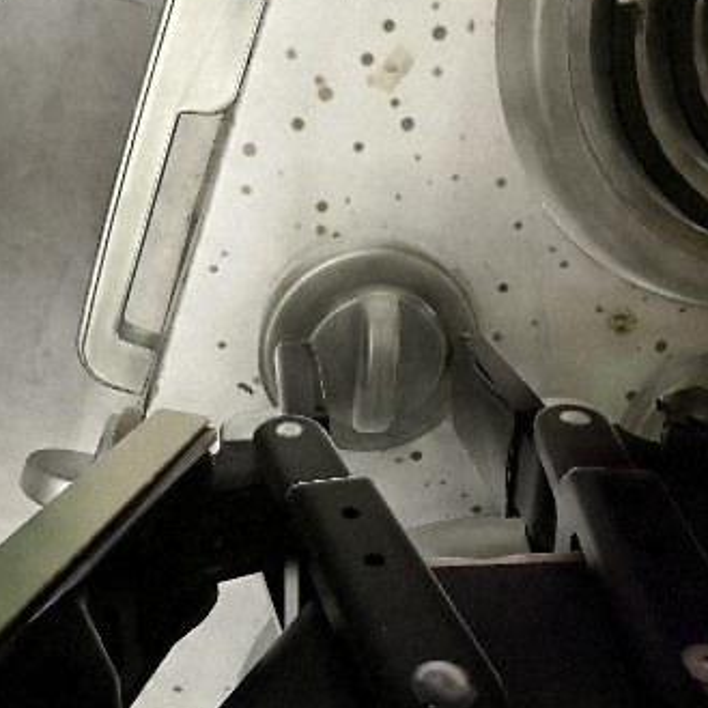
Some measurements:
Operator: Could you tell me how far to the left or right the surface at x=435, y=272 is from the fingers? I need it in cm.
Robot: 1.4 centimetres to the right
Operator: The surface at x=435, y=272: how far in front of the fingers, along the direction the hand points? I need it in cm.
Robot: Roughly 1.3 centimetres
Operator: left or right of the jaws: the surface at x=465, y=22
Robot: Right
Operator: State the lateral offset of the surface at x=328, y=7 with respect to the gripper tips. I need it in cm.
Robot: 1.1 centimetres to the left
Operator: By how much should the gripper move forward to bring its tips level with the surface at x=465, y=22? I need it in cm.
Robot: Roughly 1.9 centimetres
